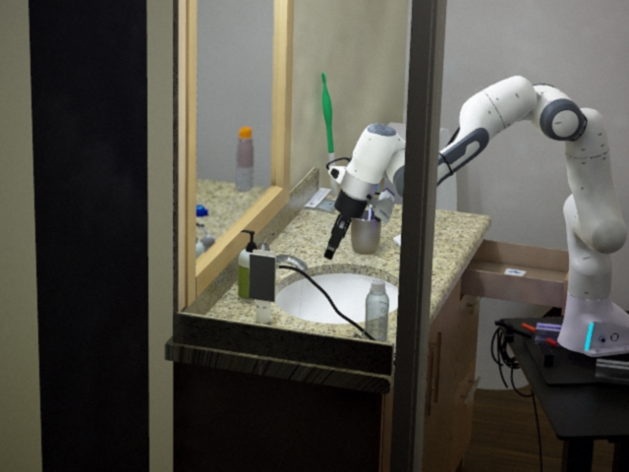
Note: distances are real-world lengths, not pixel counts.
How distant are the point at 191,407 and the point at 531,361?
0.90 m

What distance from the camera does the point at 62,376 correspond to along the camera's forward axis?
12.696 feet

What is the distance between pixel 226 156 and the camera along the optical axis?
4710mm

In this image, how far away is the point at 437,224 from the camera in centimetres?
533.6

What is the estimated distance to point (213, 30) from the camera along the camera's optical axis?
14.721 ft

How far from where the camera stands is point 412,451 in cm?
425.4

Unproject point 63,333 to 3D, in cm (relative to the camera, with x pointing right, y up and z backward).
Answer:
(-53.2, -20.7, -384.5)

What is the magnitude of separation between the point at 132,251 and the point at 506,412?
226.4cm

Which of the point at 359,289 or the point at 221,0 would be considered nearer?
the point at 221,0

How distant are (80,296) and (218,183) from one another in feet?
2.80

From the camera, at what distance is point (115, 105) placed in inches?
155.94

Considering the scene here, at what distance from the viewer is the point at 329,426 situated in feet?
14.61

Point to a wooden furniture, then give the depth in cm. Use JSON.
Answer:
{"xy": [471, 332], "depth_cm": 544.8}

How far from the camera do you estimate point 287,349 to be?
441.3 centimetres

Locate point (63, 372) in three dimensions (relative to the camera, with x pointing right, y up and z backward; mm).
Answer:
(-536, -290, -3872)

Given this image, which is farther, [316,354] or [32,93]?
[316,354]

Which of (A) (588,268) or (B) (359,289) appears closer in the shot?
(A) (588,268)

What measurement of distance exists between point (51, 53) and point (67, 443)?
0.88 metres
